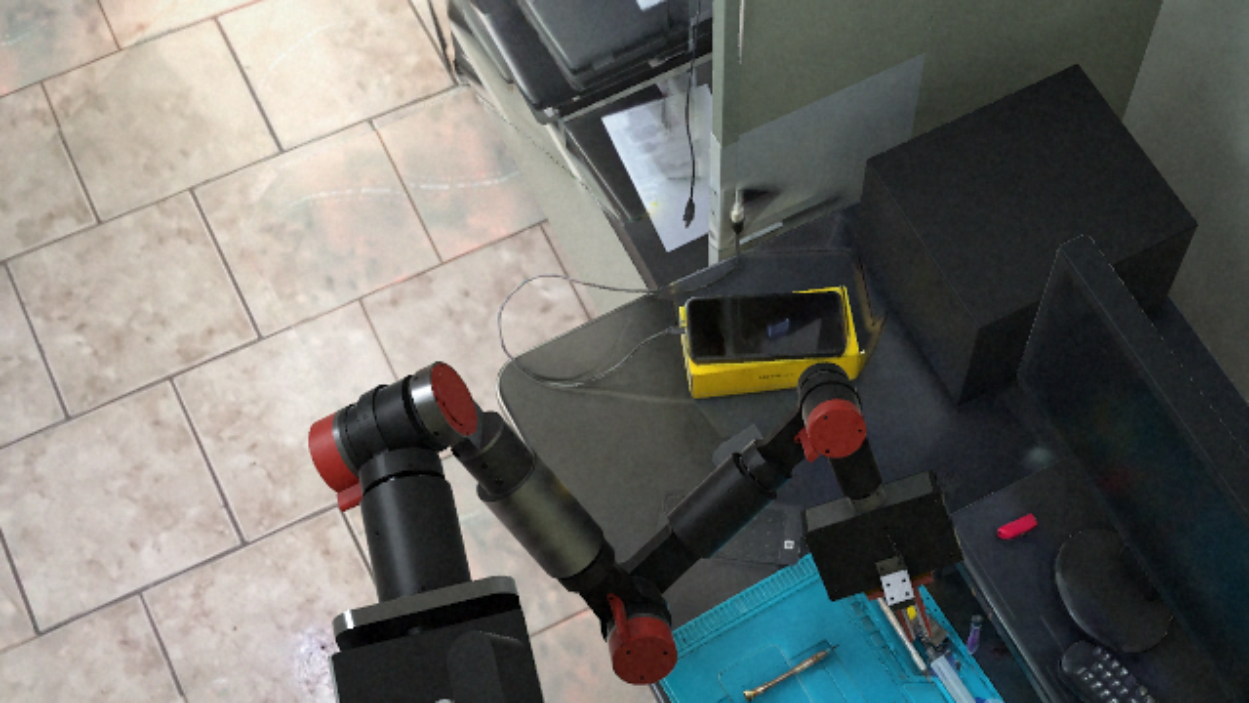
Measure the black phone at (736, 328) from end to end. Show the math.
Actual size ≈ 20.4 cm
Endpoints: (667, 332), (844, 323)
Apparent size = √((844 − 667)² + (332 − 323)²) = 177 px
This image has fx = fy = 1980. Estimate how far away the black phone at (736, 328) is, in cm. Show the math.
Depth = focal length × actual size / apparent size = 1980 × 20.4 / 177 = 228.2 cm
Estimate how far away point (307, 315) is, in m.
3.190
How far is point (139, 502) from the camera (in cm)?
304.9
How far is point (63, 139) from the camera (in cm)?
336.0
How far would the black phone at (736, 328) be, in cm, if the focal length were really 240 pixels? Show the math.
Depth = focal length × actual size / apparent size = 240 × 20.4 / 177 = 27.7 cm
